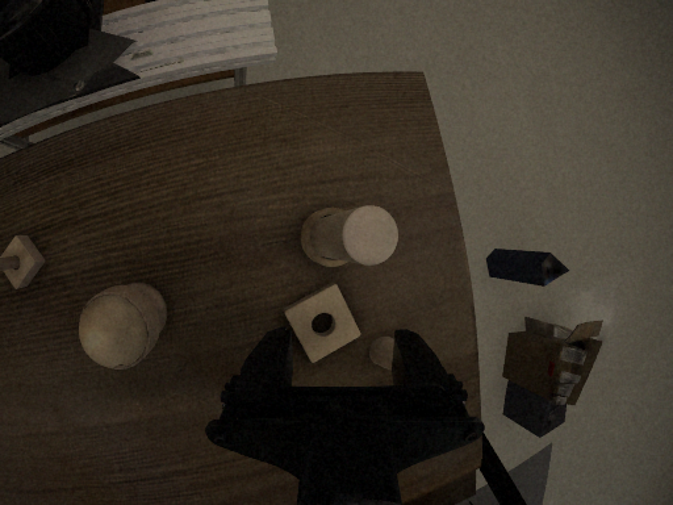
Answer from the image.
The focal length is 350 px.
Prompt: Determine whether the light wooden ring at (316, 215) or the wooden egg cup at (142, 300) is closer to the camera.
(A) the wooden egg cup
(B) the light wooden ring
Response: (A) the wooden egg cup

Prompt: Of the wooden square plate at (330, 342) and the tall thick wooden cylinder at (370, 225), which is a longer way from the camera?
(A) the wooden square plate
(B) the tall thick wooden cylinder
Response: (A) the wooden square plate

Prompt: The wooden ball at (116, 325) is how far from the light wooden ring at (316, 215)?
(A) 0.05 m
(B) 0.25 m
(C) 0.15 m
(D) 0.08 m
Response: (C) 0.15 m

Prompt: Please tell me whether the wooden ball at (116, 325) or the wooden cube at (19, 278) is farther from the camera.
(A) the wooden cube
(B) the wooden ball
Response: (A) the wooden cube

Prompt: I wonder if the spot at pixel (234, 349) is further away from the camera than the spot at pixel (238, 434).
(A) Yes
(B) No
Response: (A) Yes

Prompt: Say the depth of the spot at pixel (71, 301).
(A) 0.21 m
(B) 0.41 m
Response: (A) 0.21 m

